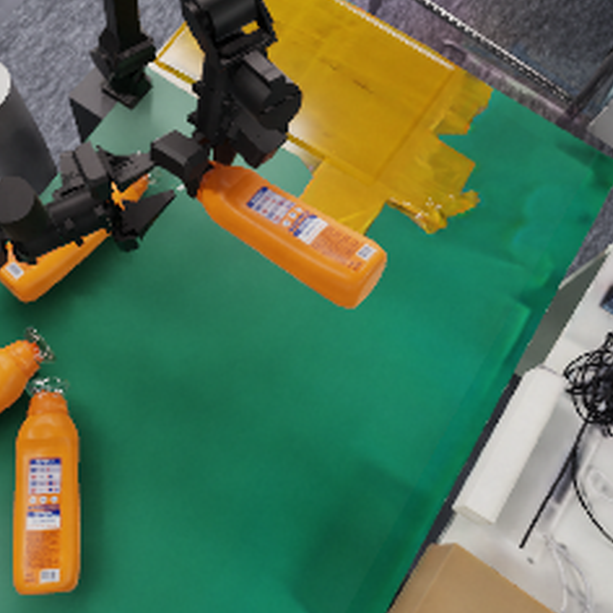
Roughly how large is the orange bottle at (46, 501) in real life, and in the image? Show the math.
Actual size ≈ 26.7 cm
Edge pixels: (46, 395), (46, 592)
Size in pixels = 592 - 395 = 197 px
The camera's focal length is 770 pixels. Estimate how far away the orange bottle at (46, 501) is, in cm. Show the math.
Depth = focal length * actual size / size in pixels = 770 * 26.7 / 197 = 104.4 cm
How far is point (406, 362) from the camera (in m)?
1.24
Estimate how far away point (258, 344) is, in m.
1.22
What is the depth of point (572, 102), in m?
2.11
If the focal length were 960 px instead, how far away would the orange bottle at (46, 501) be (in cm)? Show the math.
Depth = focal length * actual size / size in pixels = 960 * 26.7 / 197 = 130.1 cm
